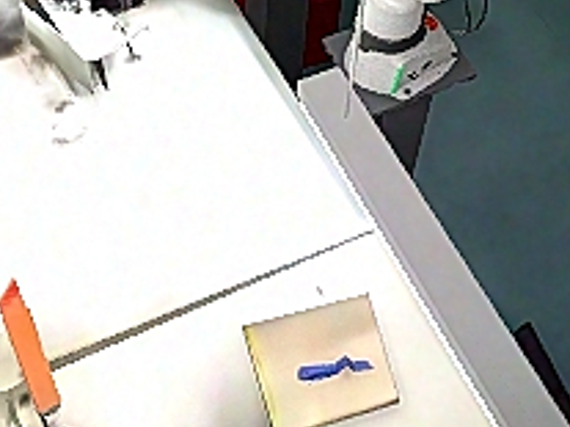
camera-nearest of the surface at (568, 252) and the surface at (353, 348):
The surface at (353, 348)
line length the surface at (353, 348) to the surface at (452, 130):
1.36 m
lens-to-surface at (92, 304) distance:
1.65 m
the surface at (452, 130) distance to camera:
2.85 m
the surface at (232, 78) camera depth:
1.88 m
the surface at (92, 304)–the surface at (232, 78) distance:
0.48 m
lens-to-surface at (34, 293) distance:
1.66 m
